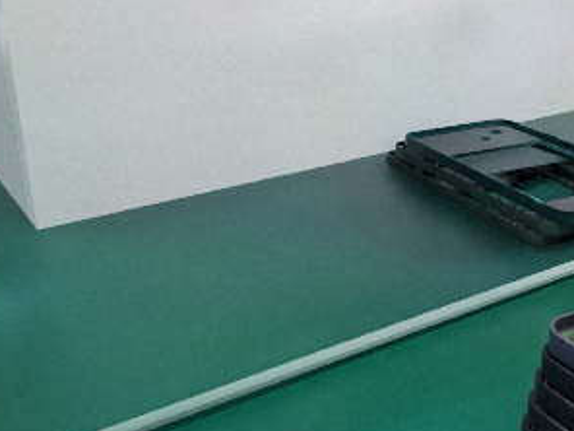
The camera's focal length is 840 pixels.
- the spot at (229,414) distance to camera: 30 cm
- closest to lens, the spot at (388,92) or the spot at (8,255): the spot at (8,255)
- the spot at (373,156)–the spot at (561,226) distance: 19 cm
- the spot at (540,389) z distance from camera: 23 cm
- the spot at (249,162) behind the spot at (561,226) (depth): 13 cm
